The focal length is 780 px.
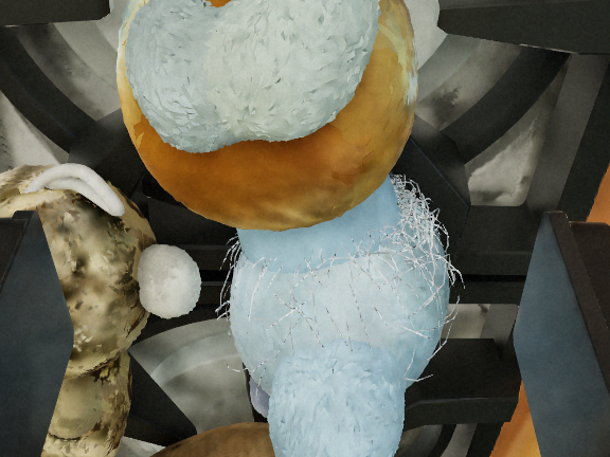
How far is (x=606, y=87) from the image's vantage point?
145 mm

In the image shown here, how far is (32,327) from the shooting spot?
0.278ft

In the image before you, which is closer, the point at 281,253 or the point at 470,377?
the point at 281,253

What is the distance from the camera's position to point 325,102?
0.09 metres

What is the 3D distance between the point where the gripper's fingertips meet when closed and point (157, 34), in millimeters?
33

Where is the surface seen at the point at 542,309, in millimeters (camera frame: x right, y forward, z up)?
(26, 86, -9)

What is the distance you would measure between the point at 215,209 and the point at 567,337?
5.4cm

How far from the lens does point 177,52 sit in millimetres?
95

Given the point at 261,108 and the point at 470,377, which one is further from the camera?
the point at 470,377

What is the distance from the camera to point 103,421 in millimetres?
142

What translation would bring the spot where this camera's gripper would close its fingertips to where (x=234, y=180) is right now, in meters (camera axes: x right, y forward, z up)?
(-0.008, 0.010, 0.010)

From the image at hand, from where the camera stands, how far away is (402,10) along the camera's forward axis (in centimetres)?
10.9

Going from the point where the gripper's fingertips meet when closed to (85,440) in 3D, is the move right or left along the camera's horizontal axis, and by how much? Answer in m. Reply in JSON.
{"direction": "left", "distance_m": 0.039}

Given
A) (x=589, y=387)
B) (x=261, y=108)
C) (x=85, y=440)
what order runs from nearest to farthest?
(x=589, y=387) < (x=261, y=108) < (x=85, y=440)

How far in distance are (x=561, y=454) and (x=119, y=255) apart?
73mm

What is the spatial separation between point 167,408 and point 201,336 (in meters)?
0.02

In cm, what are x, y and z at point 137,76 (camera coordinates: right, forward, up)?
(-2.1, 9.9, 1.9)

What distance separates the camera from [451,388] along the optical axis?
196mm

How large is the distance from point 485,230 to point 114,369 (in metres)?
0.09

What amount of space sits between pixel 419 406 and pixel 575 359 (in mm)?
124

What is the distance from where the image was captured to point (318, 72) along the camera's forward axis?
0.09 meters

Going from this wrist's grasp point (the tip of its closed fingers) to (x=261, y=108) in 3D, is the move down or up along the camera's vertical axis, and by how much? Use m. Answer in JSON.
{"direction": "up", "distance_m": 0.018}

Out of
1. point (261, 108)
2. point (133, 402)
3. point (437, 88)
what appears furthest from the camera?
point (133, 402)

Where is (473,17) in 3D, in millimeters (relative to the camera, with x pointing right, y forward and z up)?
(27, 122, 33)

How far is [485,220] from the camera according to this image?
181 millimetres

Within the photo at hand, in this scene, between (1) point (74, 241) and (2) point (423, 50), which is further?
(2) point (423, 50)

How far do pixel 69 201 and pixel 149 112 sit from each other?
3.2 centimetres
